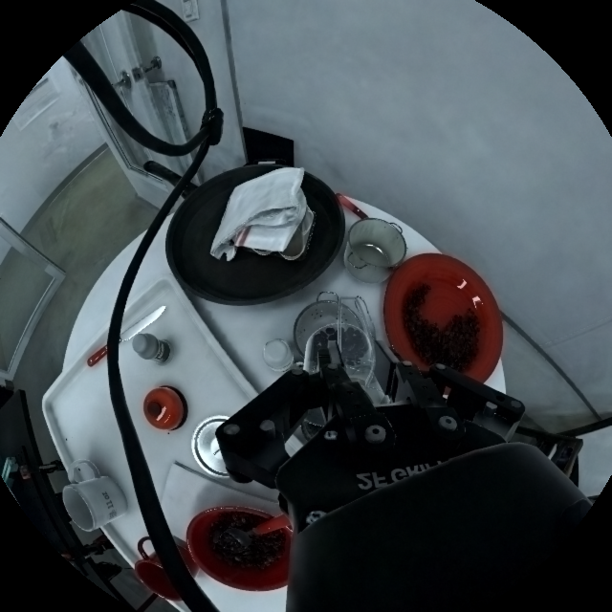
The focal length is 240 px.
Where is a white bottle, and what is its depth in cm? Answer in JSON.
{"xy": [279, 362], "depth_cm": 28.5}
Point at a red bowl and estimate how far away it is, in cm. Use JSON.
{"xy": [197, 541], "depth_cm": 19.6}
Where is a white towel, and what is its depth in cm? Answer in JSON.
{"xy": [283, 208], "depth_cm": 32.4}
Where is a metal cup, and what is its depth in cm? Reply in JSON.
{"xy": [374, 249], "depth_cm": 42.6}
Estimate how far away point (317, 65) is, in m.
0.323
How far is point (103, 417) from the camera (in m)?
0.290
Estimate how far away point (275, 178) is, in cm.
37.0
